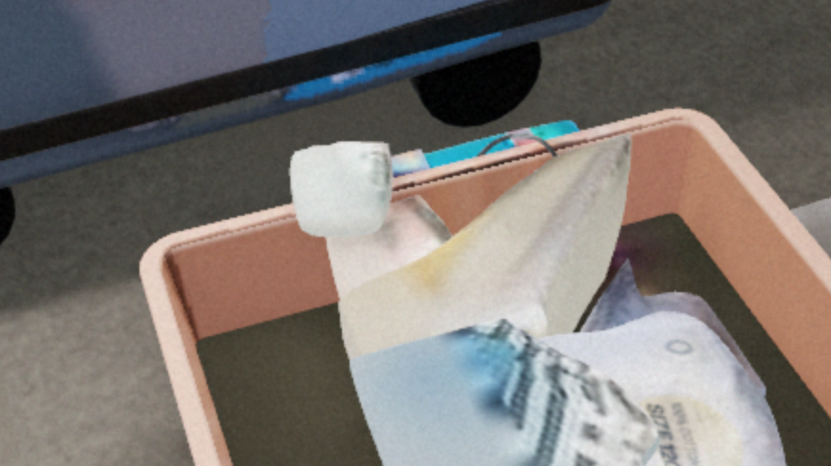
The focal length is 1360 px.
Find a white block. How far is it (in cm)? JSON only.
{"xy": [331, 178], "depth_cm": 92.5}
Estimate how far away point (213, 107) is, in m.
1.066
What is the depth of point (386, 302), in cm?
82.6
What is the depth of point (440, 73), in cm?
121.3
